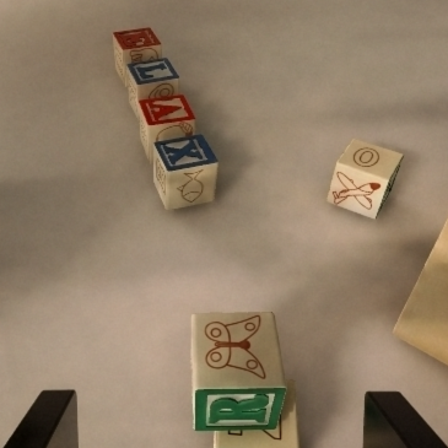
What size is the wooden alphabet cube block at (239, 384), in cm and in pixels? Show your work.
Real size ≈ 4.1 cm
Endpoints: (239, 313), (239, 430)
Size in pixels = 430 − 313 = 117 px
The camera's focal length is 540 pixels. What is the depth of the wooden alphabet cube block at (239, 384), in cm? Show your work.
Depth = focal length × real size ÷ size in pixels = 540 × 4.1 ÷ 117 = 18.9 cm
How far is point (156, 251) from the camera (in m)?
0.29
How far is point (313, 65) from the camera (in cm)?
44.4
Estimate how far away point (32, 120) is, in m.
0.38
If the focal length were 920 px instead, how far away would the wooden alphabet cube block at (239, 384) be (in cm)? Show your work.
Depth = focal length × real size ÷ size in pixels = 920 × 4.1 ÷ 117 = 32.2 cm
